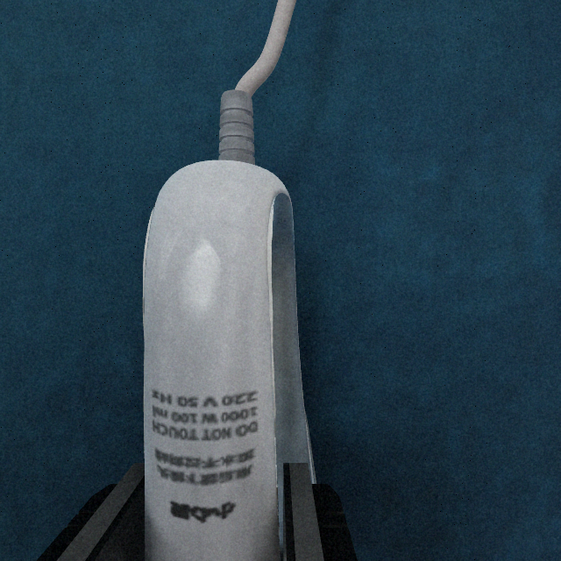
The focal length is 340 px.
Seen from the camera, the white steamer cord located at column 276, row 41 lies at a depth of 11.8cm.
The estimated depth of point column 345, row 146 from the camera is 18.7cm.
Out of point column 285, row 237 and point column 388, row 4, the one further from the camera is point column 388, row 4.
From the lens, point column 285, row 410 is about 12.3cm away.
